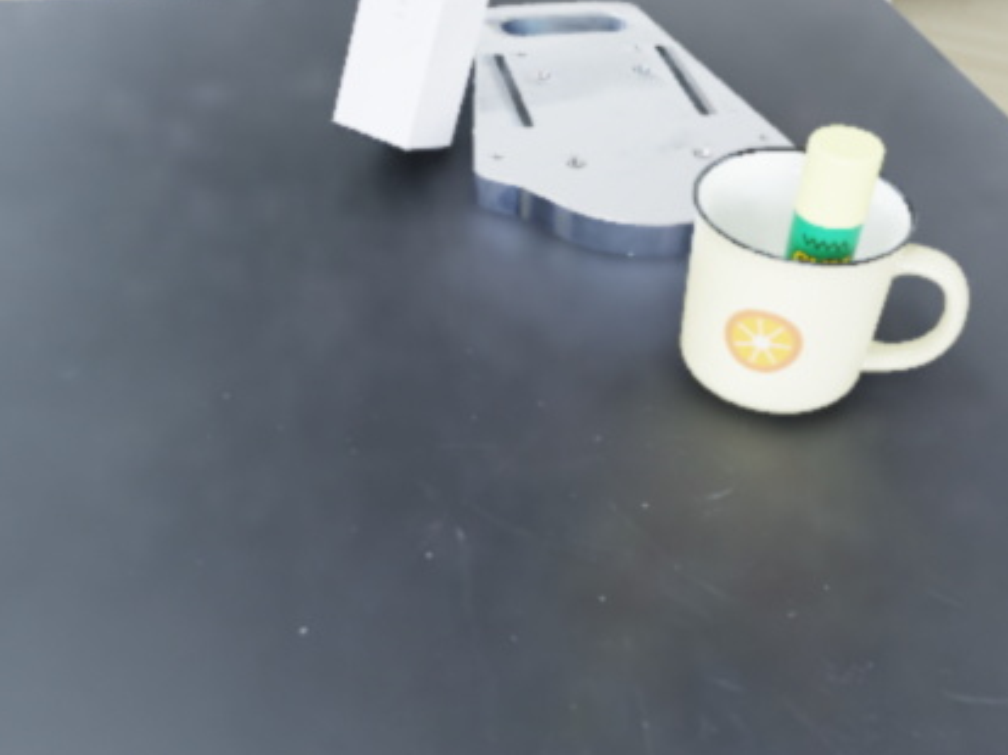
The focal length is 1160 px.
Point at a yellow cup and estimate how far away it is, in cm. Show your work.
Position in the image: (756, 349)
Edge pixels: (689, 272), (968, 293)
Span in pixels = √((968 − 689)² + (293 − 272)²) = 280 px
Physical span ≈ 11.9 cm
Depth = focal length × physical span / span in pixels = 1160 × 11.9 / 280 = 49.3 cm
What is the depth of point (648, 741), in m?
0.407
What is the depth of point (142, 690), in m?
0.411
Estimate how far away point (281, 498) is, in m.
0.481
